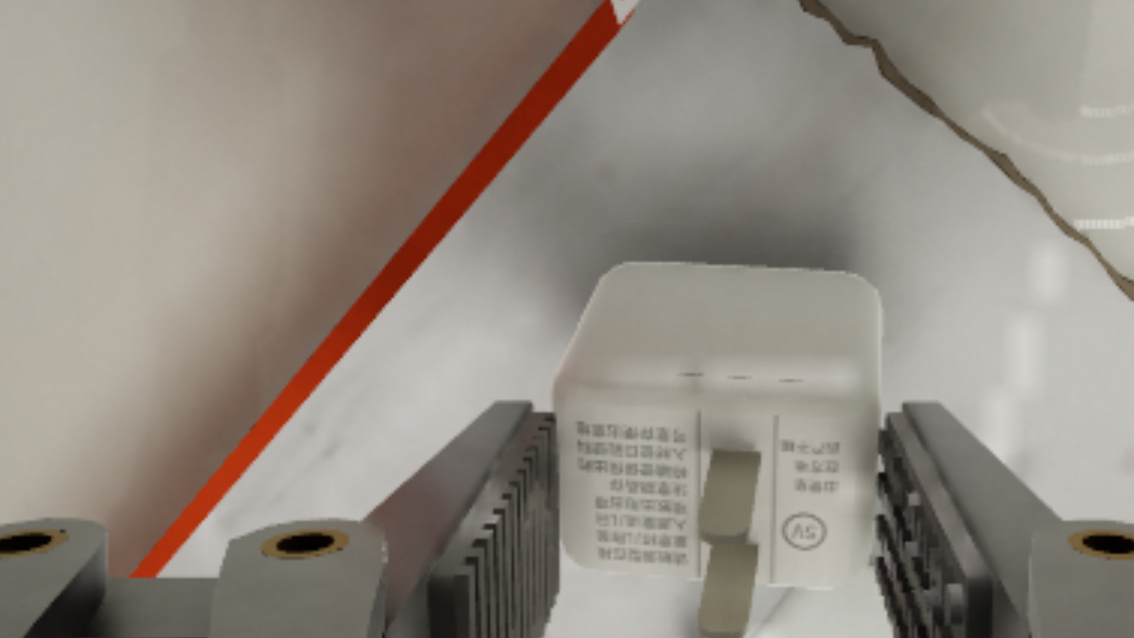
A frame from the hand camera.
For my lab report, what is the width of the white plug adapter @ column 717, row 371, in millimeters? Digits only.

37

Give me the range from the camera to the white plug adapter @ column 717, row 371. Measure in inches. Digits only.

6

